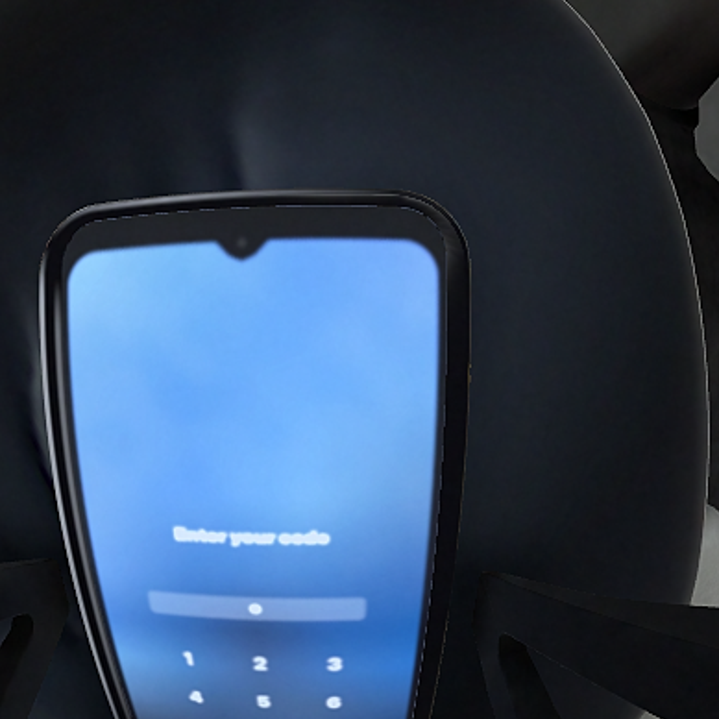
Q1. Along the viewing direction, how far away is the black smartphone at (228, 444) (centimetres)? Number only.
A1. 7.8

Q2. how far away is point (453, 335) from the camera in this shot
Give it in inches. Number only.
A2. 3.1

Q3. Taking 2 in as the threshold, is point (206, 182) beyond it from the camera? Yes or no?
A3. Yes

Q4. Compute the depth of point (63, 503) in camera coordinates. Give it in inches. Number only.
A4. 2.9

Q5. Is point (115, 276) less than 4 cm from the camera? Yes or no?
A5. No

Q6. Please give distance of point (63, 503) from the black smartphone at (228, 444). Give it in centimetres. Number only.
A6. 3.8

